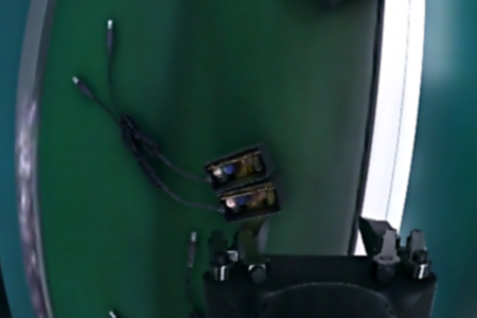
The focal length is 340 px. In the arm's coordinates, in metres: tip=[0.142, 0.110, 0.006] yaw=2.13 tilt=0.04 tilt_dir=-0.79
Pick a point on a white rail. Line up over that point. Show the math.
White rail: at (401, 117)
Where the gripper would land: (315, 198)
Error right in the picture ≈ 0.073 m
Error up in the picture ≈ 0.073 m
Picture right, in the arm's axes = (cos(yaw), sin(yaw)) = (cos(2.13), sin(2.13)) = (-0.531, 0.848)
Picture up, in the arm's axes = (-sin(yaw), cos(yaw)) = (-0.848, -0.531)
Move = error right · picture right + error up · picture up = 0.073 · (-0.531, 0.848) + 0.073 · (-0.848, -0.531) = (-0.101, 0.023) m
Goal = tip + move = (0.142, 0.110) + (-0.101, 0.023) = (0.041, 0.133) m
Distance to move = √((-0.101)² + 0.023²) = 0.104 m
Lined up before the move (within 0.02 m)? 0.104 ≥ 0.02, so no
